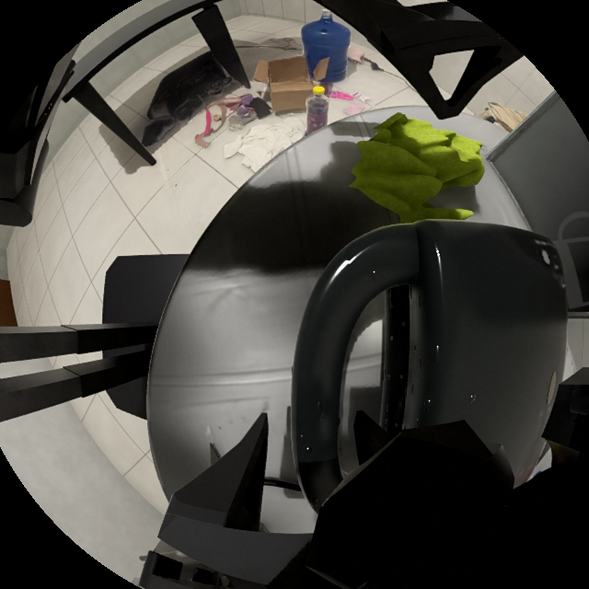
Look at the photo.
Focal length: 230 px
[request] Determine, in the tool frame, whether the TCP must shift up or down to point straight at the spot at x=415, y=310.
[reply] up
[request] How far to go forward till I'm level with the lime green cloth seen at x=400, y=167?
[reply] ~7.7 cm
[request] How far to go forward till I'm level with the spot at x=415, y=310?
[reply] ~0.8 cm
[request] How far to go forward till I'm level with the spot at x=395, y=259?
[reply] ~1.2 cm
